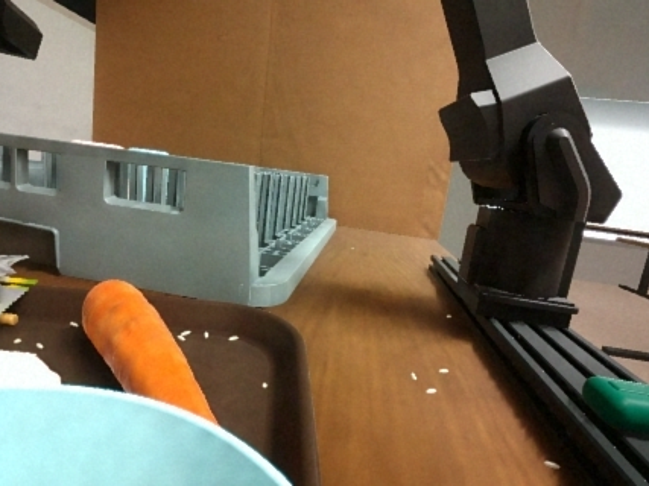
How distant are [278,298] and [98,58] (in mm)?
852

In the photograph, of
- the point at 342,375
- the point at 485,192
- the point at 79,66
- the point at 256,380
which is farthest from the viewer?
the point at 79,66

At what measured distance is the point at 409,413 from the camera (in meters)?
0.167

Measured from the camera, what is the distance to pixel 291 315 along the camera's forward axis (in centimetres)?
26.5

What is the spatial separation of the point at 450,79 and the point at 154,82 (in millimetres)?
628

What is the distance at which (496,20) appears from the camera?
22.1cm

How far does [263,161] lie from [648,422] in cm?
75.1

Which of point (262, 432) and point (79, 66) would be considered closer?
point (262, 432)

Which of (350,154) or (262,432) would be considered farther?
(350,154)

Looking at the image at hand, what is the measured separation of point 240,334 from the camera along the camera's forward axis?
211 mm

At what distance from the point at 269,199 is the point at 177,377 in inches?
12.13

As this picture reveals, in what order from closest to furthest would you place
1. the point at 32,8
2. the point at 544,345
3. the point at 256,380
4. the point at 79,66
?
the point at 256,380, the point at 544,345, the point at 32,8, the point at 79,66

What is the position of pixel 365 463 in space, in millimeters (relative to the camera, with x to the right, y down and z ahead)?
(15, 81, 134)

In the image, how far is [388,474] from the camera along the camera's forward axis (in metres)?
0.131

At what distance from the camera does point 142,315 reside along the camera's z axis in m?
0.156

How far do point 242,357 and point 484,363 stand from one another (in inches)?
5.77

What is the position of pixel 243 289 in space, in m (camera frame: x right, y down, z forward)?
(-0.058, 0.033, 0.265)

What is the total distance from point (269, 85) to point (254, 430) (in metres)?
0.757

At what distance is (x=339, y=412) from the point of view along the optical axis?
162 millimetres

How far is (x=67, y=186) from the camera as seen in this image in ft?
0.886

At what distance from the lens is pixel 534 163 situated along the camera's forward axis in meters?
0.216

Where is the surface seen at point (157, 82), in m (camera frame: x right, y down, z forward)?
(-0.367, -0.353, 0.811)

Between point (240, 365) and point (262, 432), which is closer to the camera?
point (262, 432)
